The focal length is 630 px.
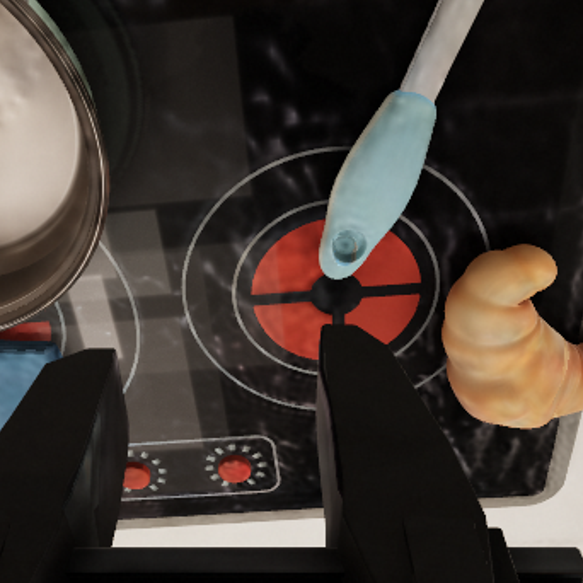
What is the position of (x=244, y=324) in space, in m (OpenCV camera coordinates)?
(-0.015, 0.010, 0.195)

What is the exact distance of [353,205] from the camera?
165 mm

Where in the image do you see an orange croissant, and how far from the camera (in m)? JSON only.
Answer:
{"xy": [490, 316], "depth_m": 0.176}

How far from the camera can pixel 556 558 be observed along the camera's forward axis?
87 millimetres

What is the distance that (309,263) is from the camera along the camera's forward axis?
185 millimetres

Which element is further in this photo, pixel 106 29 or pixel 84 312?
pixel 84 312

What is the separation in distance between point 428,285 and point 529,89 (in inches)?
2.32

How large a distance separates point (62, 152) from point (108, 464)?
0.093 meters

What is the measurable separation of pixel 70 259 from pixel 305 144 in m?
0.066

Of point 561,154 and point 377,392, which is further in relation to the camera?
point 561,154

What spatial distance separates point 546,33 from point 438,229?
5.4 centimetres

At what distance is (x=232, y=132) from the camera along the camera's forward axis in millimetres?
163

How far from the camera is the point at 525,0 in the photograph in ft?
0.496

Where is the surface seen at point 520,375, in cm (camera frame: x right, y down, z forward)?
(6.4, 2.4, 18.1)

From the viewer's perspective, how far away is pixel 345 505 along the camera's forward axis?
0.082 m

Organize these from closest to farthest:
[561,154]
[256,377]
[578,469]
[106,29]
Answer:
[106,29]
[561,154]
[256,377]
[578,469]

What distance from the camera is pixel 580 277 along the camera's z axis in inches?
7.54

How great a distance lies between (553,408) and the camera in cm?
18.6
